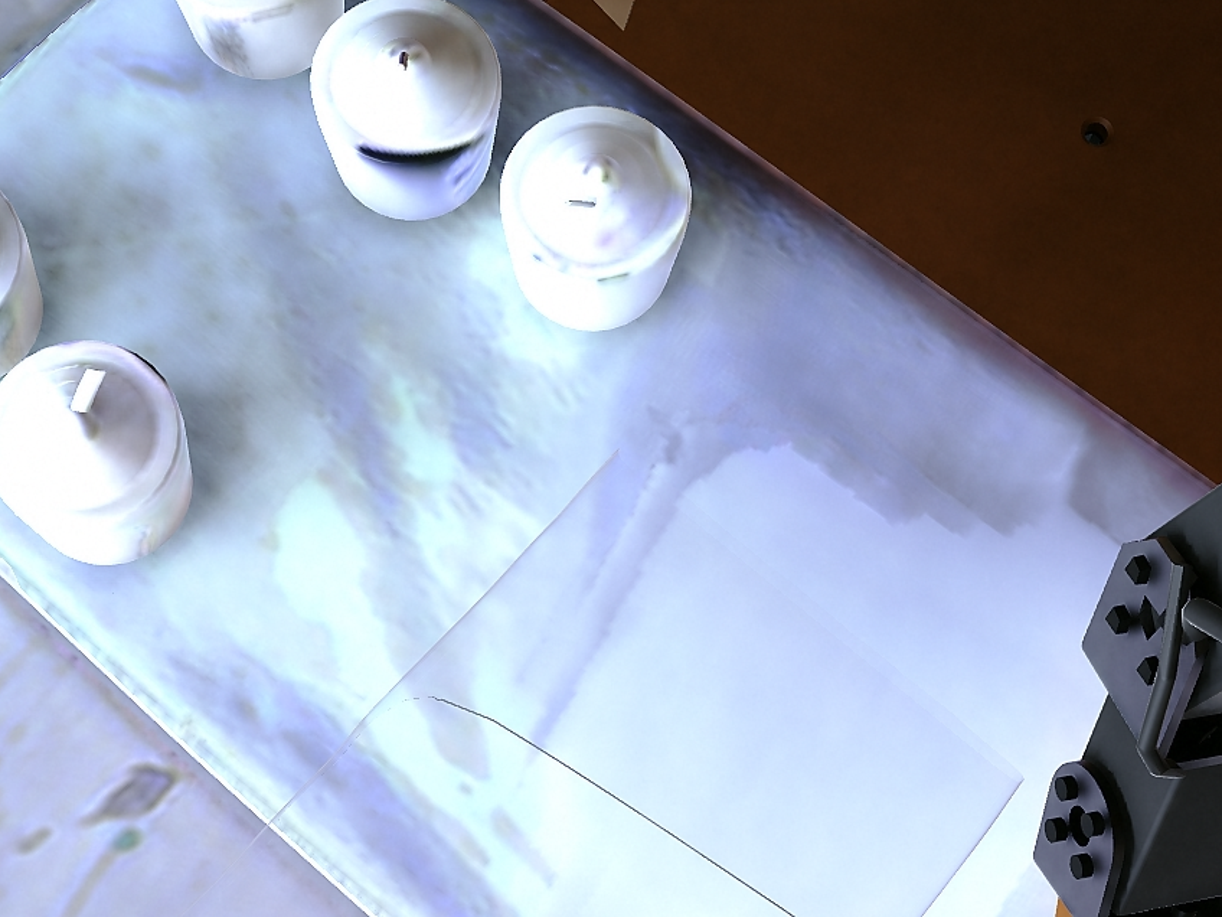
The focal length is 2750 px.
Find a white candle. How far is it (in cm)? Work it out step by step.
Pixel: (395, 87)
Endpoints: (314, 107), (499, 107)
Apparent size = 499 − 314 = 185 px
Real size ≈ 3.8 cm
Distance = focal length × real size / apparent size = 2750 × 3.8 / 185 = 56.5 cm
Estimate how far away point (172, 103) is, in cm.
60.0
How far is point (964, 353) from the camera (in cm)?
59.7
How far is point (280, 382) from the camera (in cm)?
58.4
